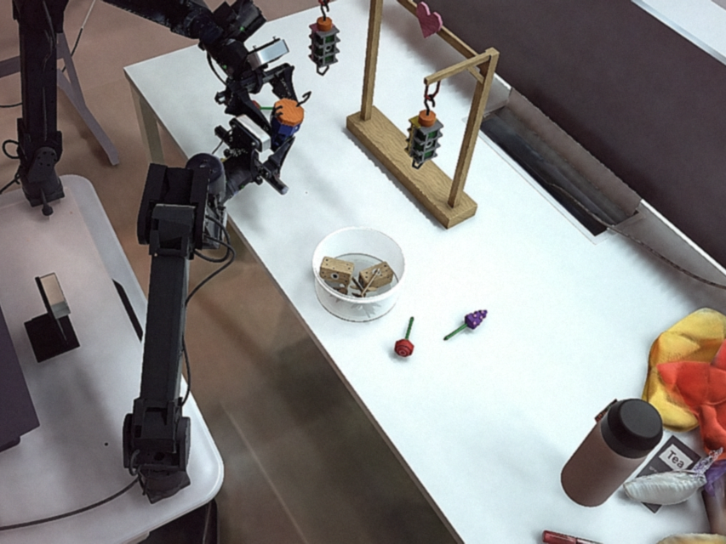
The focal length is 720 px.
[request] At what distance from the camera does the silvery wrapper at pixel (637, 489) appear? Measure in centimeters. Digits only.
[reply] 102.9
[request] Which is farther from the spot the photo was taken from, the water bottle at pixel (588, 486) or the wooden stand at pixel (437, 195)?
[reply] wooden stand
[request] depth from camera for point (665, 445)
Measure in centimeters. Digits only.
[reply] 109.9
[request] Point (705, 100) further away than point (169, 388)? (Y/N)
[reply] Y.
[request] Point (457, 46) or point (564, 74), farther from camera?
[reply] point (564, 74)
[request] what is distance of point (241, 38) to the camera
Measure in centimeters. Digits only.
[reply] 125.0
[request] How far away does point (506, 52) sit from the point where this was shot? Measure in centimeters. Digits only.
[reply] 153.9
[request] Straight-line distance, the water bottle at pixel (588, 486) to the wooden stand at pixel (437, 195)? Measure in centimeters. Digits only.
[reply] 58.9
